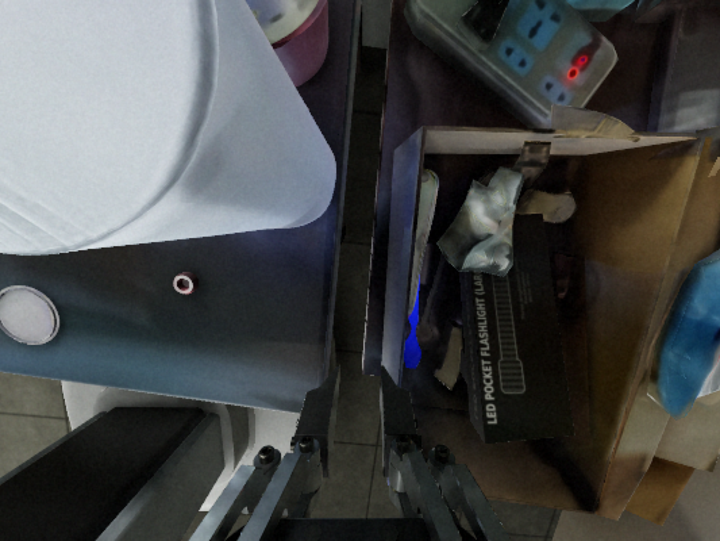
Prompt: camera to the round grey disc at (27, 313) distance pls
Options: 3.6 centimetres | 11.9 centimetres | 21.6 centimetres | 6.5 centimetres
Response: 21.6 centimetres

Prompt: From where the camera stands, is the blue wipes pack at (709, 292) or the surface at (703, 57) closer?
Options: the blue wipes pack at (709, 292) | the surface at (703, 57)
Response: the blue wipes pack at (709, 292)

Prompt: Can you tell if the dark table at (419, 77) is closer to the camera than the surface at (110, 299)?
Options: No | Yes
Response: No

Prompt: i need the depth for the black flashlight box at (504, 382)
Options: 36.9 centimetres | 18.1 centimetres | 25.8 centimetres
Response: 25.8 centimetres

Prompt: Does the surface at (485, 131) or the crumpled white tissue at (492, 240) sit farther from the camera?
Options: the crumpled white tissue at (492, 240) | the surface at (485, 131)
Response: the crumpled white tissue at (492, 240)

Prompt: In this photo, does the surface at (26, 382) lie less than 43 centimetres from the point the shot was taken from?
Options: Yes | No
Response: No

